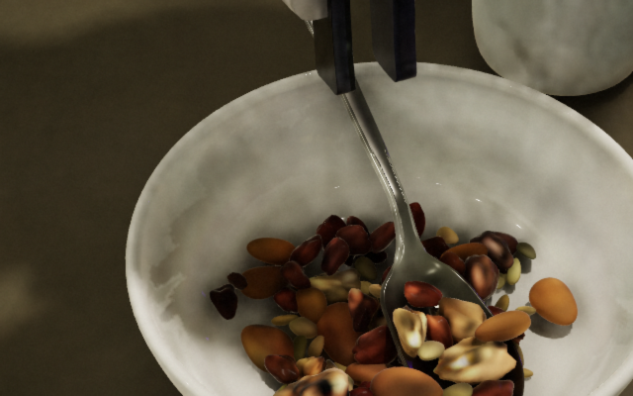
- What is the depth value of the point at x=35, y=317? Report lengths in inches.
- Roughly 15.3 inches.
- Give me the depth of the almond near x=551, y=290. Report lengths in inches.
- 13.9 inches from the camera.
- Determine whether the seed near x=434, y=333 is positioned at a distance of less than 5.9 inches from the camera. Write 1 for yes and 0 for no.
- 0
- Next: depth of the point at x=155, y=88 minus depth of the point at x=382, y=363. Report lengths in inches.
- I'd say 5.4 inches.
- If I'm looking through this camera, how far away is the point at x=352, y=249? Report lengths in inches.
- Approximately 14.8 inches.
